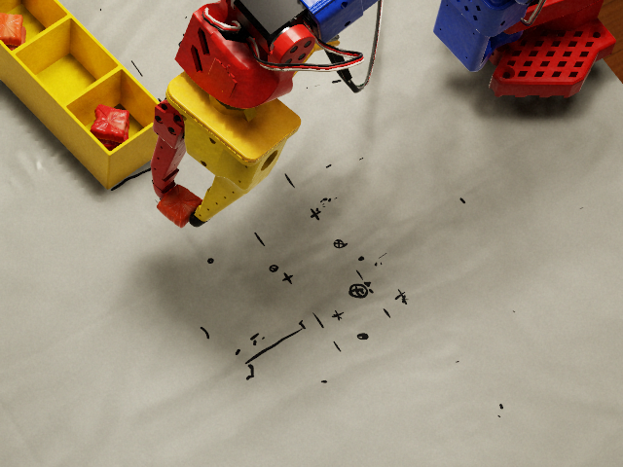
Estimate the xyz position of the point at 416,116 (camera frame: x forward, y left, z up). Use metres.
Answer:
(1.346, -0.067, 0.075)

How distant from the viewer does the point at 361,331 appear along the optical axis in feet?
4.148

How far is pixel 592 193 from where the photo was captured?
1331mm

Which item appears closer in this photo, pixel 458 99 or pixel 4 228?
pixel 4 228

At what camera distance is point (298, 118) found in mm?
1167

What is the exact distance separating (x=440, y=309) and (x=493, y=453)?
9.8cm

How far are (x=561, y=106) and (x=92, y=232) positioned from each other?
0.316 metres

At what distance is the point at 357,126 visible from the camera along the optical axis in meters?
1.337

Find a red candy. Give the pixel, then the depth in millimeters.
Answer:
(106,129), 1278 millimeters

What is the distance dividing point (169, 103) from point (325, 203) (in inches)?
7.27

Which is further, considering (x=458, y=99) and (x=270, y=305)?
(x=458, y=99)

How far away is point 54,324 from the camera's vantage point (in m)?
1.244

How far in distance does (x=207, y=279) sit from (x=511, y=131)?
22.6 centimetres

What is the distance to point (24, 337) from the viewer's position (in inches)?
48.73

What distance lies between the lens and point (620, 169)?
134.3 centimetres

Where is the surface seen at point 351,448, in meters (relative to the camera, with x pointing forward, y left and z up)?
(1.225, -0.023, -0.125)

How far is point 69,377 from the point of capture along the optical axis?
1.228m
